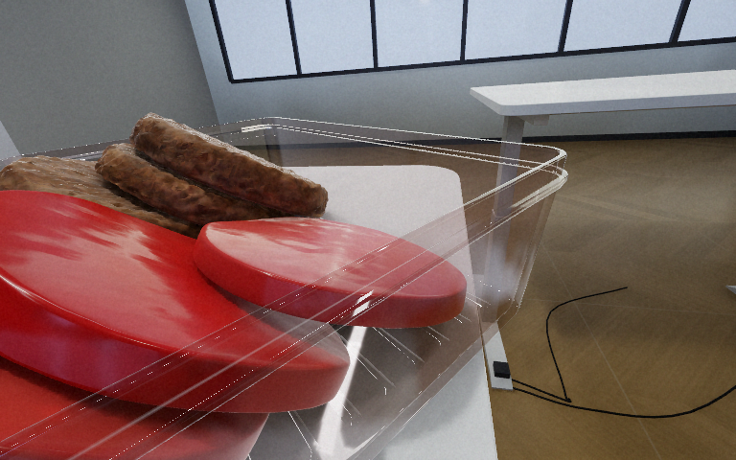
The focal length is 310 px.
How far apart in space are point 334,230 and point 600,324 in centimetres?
140.7

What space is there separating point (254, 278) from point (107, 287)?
23 mm

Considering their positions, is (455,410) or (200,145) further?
(200,145)

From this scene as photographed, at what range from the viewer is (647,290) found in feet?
4.26

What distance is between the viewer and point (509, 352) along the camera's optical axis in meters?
1.07

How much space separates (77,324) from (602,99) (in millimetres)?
752

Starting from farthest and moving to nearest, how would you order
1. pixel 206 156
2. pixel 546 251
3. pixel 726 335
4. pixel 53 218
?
pixel 546 251
pixel 726 335
pixel 206 156
pixel 53 218

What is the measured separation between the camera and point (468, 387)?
0.08m

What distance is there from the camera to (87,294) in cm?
4.2

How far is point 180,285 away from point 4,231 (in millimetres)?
25

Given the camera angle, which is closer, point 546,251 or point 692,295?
point 692,295

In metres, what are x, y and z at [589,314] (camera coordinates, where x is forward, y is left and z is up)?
(1.202, -0.866, -0.331)

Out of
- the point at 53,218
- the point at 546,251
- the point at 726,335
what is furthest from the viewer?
the point at 546,251

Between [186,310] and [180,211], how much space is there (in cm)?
7.3

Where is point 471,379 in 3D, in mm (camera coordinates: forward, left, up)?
(83, -28, -40)

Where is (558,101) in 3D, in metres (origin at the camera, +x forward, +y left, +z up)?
(0.591, -0.365, 0.247)

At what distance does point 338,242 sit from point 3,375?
0.08 meters

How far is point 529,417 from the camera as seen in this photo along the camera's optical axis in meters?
0.87

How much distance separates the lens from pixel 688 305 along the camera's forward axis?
120.9cm

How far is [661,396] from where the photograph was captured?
35.44 inches

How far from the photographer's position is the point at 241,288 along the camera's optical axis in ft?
0.21

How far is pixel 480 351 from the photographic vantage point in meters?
0.09

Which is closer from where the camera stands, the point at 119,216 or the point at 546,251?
the point at 119,216
